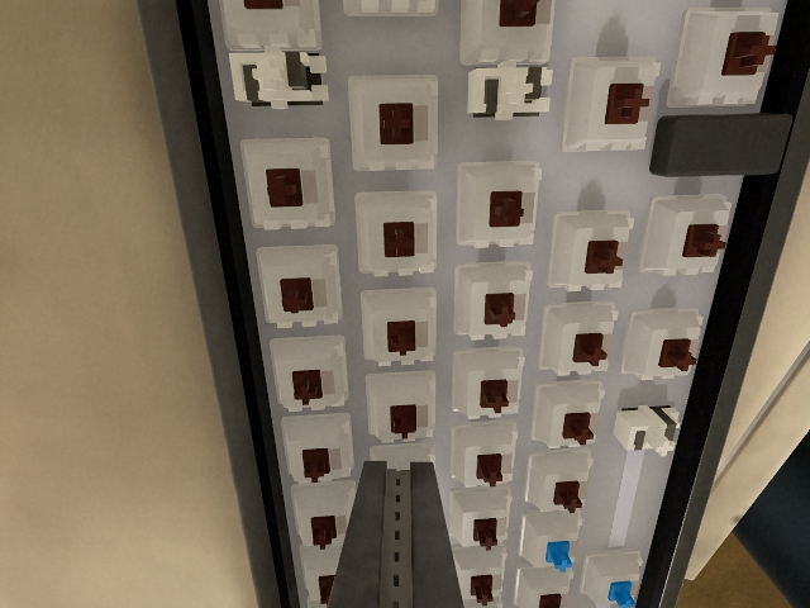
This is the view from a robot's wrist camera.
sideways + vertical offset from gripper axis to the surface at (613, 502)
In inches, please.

Right: 2.2 inches and down: 0.6 inches

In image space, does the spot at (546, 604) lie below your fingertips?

Yes

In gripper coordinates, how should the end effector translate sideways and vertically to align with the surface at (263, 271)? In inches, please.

Left: 1.0 inches and up: 2.0 inches

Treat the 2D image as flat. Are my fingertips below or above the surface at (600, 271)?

Below

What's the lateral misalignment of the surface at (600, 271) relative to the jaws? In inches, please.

Right: 1.5 inches

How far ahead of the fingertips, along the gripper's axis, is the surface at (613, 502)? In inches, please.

Approximately 0.7 inches

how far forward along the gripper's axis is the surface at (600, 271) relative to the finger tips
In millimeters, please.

Approximately 9 millimeters

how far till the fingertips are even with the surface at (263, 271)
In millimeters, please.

Approximately 5 millimeters

